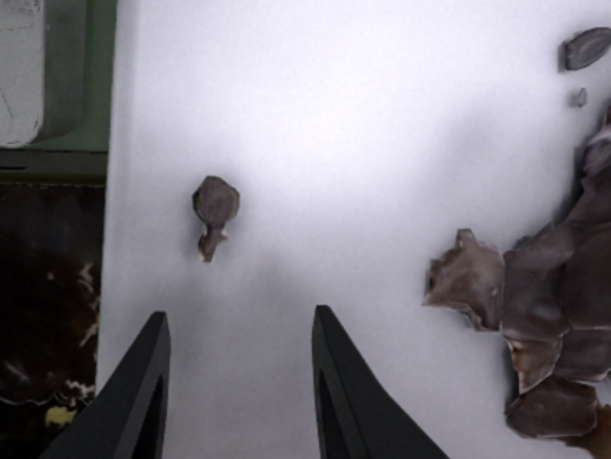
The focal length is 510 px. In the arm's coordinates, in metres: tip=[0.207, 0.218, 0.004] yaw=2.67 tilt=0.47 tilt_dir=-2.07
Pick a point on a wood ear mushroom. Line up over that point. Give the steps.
Wood ear mushroom: at (220, 196)
Spot straight below the gripper: (239, 260)
Offset right in the image ≈ -0.006 m
Offset up in the image ≈ 0.024 m
Image right, in the arm's axes = (cos(yaw), sin(yaw)) = (cos(2.67), sin(2.67)) = (-0.891, 0.454)
Image up, in the arm's axes = (-sin(yaw), cos(yaw)) = (-0.454, -0.891)
Move = offset right × image right + offset up × image up = -0.006 × (-0.891, 0.454) + 0.024 × (-0.454, -0.891) = (-0.006, -0.024) m
Target = tip + move = (0.207, 0.218) + (-0.006, -0.024) = (0.201, 0.194) m
Distance to move = √((-0.006)² + (-0.024)²) = 0.025 m
Already lined up (within 0.02 m)? 0.025 ≥ 0.02, so no
